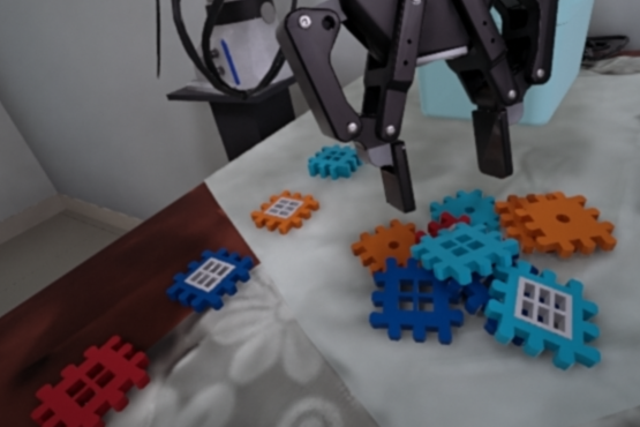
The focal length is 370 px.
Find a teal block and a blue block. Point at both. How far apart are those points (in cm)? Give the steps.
Teal block: pixel (459, 254), depth: about 20.8 cm
Blue block: pixel (196, 292), depth: about 23.6 cm
Offset across the image: about 16.2 cm
Depth offset = 23.6 - 20.8 = 2.8 cm
Straight-line distance = sqrt(offset across the image^2 + depth offset^2) = sqrt(16.2^2 + 2.8^2) = 16.4 cm
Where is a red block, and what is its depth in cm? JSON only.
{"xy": [129, 365], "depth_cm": 19.6}
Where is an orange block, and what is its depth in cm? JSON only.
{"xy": [554, 225], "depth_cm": 22.2}
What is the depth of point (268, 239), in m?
0.283
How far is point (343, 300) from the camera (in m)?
0.218
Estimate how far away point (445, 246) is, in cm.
21.7
